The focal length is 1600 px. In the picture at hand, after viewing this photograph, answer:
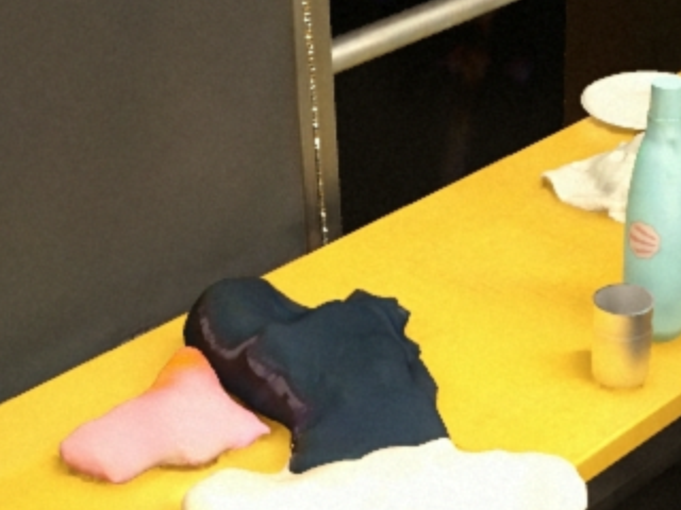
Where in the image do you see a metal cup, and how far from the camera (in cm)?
(624,351), 145.8 cm

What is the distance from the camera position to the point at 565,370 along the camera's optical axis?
1.52 meters

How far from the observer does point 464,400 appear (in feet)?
4.86

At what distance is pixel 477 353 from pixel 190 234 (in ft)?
1.12

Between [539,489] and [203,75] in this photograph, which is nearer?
[539,489]

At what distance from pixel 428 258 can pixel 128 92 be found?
0.37 meters

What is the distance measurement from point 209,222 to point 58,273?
0.19 metres

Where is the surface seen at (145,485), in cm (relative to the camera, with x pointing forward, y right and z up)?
(139.4, -16.9, -20.0)

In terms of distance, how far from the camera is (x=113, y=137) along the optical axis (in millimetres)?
1571

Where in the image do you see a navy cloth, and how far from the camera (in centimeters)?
[345, 364], 142.5 centimeters

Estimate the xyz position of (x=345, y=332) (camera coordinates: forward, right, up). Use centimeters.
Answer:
(146.1, 0.5, -7.1)

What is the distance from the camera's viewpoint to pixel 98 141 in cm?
156.0

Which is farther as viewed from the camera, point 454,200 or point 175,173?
point 454,200

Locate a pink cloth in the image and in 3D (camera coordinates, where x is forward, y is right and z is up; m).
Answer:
(135,432), at (1.417, -0.181, -0.157)

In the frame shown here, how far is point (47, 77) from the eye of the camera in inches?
58.85

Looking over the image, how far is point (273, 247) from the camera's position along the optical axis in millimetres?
1777

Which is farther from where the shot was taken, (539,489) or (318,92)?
(318,92)

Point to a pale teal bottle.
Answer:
(665, 166)

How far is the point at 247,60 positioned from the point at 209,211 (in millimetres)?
164

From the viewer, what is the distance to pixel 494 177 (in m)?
1.88

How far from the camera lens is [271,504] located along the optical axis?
1287mm
